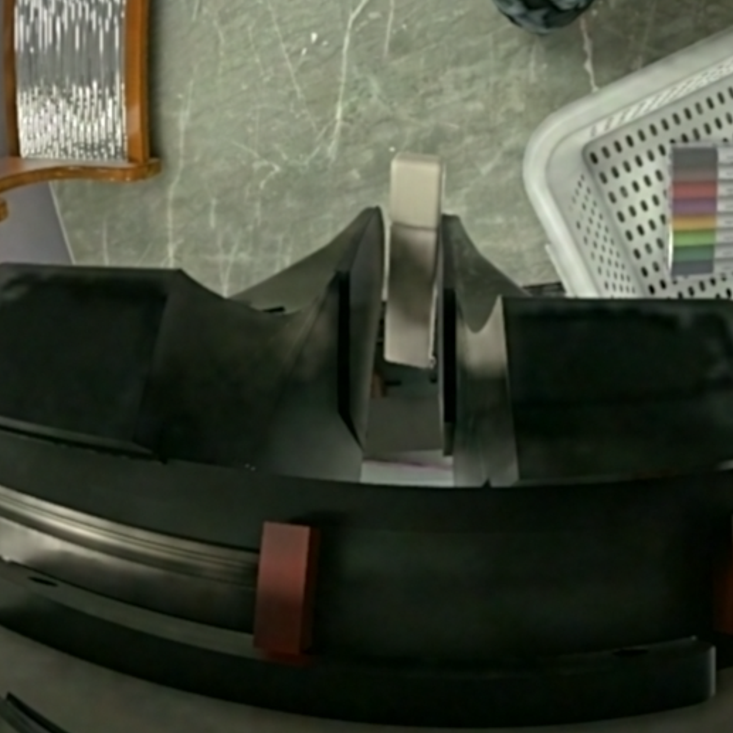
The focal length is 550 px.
is the camera less than 9 cm away from the spot at pixel x=78, y=326
Return a boolean. True
camera distance: the spot at pixel x=513, y=376 less than the flat rectangular pack at x=720, y=217? Return a boolean. True
distance camera the spot at pixel x=662, y=4
Give it in centimeters. Number only. 26.7
How far is the flat rectangular pack at x=720, y=217 from the spot at pixel x=27, y=637 (centimeters)? Number only. 41.0
